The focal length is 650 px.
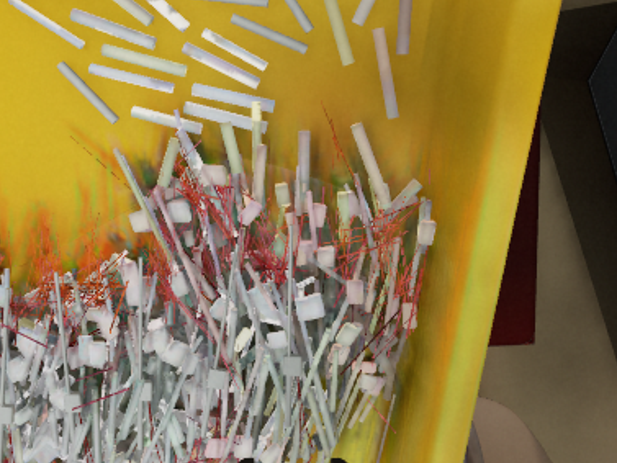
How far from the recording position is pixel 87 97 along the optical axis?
0.726ft

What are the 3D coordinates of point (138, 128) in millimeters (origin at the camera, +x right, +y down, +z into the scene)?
(-61, -37, 227)

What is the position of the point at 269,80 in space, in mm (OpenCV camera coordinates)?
(-14, -52, 222)

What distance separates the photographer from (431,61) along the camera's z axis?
0.717 feet

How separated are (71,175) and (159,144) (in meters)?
0.036

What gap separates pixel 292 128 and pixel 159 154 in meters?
0.049

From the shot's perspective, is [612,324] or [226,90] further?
[612,324]

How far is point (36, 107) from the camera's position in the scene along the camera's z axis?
226 millimetres

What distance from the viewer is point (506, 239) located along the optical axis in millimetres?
202

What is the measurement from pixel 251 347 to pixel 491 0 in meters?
0.143

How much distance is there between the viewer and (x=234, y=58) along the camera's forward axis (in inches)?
8.66

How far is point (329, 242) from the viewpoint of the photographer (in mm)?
233

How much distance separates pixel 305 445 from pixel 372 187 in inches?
3.94

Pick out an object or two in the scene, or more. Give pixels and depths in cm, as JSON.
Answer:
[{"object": "pale grey cylinder", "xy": [146, 41], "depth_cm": 21.5}]

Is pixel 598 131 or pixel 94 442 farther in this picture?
pixel 598 131

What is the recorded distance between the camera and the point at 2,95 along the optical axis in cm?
22.5

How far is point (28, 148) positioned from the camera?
0.753 feet
